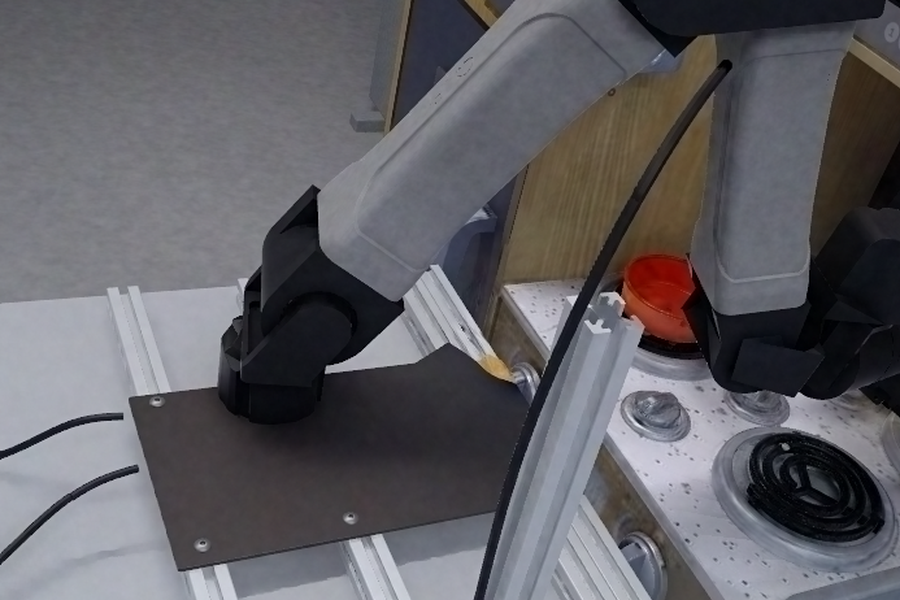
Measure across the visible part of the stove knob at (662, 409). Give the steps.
True size ~ 3.7 cm
Edge pixels: (632, 409), (680, 409)
Apparent size = 680 - 632 = 48 px
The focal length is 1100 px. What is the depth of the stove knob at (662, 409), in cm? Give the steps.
Distance = focal length * true size / apparent size = 1100 * 3.7 / 48 = 84.8 cm
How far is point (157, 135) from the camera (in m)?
2.166
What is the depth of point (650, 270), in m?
0.926
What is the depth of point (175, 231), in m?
1.930
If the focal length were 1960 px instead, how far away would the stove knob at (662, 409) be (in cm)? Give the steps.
Distance = focal length * true size / apparent size = 1960 * 3.7 / 48 = 151.1 cm
